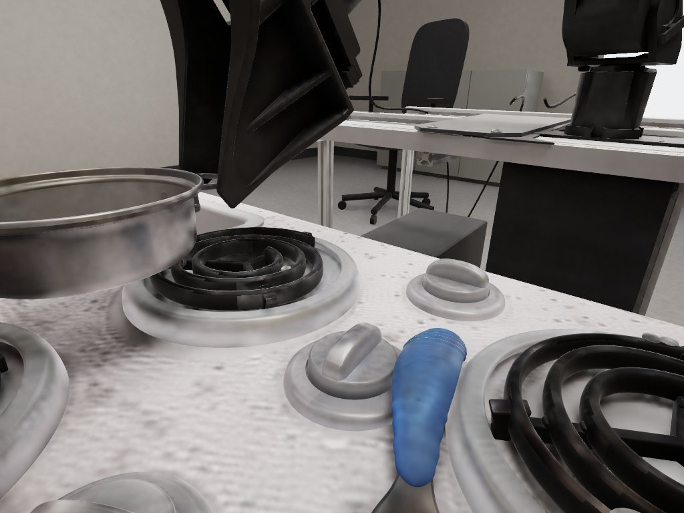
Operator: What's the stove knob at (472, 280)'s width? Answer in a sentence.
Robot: Measured across, the stove knob at (472, 280) comes to 3.5 centimeters.
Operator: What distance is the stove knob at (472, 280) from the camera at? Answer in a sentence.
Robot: In this image, the depth of the stove knob at (472, 280) is roughly 21.8 centimeters.
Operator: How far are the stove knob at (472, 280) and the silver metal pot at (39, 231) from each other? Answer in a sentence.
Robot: As the crow flies, the stove knob at (472, 280) to the silver metal pot at (39, 231) is 18.9 centimeters.
